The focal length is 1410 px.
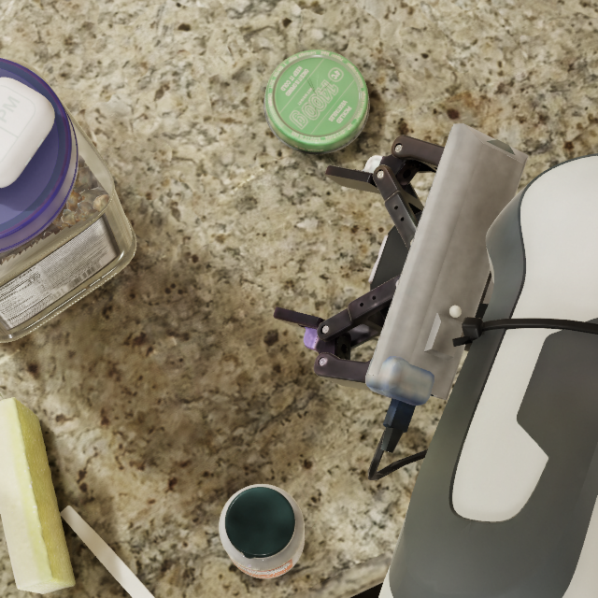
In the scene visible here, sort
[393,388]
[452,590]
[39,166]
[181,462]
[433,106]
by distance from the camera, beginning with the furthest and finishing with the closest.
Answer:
[433,106] → [181,462] → [39,166] → [393,388] → [452,590]

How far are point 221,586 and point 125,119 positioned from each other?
1.072ft

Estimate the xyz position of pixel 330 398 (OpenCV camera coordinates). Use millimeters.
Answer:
(21, 65, 925)

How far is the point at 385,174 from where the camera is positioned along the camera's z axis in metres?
0.83

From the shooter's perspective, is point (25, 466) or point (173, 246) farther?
point (173, 246)

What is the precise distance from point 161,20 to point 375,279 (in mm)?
299

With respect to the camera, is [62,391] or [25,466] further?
[62,391]

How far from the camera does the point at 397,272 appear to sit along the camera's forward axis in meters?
0.80

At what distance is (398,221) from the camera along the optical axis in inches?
31.73

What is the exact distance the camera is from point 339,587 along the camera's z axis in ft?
2.94

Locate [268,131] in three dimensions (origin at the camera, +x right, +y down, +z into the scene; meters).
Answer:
(-0.021, -0.116, 0.975)

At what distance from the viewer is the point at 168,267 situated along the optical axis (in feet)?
3.12

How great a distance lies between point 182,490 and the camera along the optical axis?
91.0 cm

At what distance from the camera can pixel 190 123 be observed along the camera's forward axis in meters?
0.98

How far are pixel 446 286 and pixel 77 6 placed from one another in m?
0.44

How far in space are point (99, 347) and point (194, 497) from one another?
119 millimetres

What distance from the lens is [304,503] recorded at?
90.8cm
